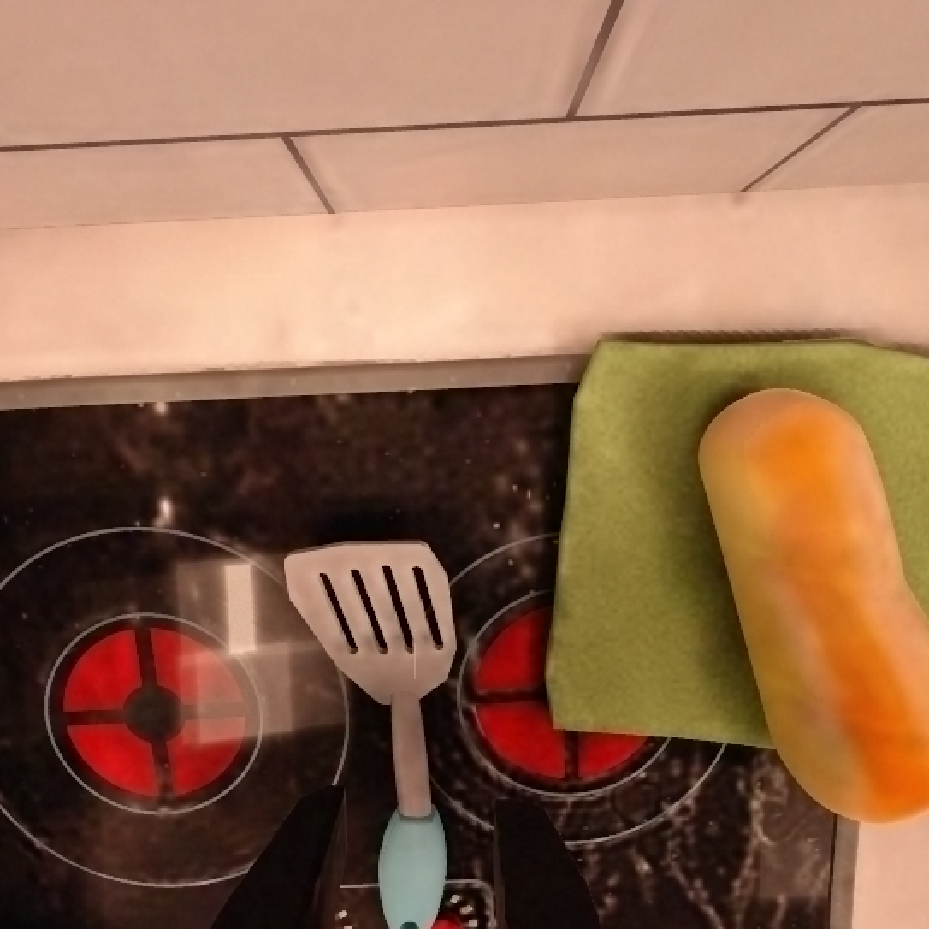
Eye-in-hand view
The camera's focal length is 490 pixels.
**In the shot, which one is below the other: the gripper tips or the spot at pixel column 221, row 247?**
The gripper tips.

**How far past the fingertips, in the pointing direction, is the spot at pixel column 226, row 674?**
About 0.5 inches.

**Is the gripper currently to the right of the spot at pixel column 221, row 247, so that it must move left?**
Yes.

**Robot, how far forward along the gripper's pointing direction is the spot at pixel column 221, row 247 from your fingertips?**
About 0.8 inches.

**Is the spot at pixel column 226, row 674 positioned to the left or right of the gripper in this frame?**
Left.

